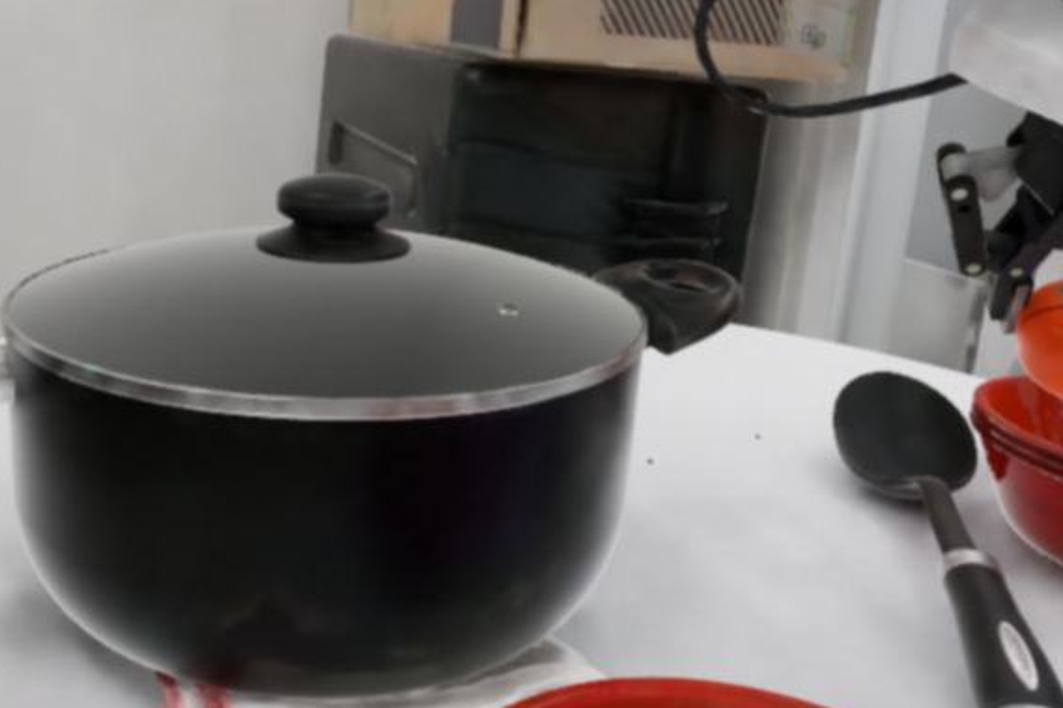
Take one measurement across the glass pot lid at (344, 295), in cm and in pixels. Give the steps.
True size: about 24.1 cm
Opposite edges: (5, 295), (627, 295)
Apparent size = 627 - 5 = 622 px
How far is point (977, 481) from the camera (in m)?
0.62
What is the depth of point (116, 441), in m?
0.33
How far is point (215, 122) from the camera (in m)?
1.63
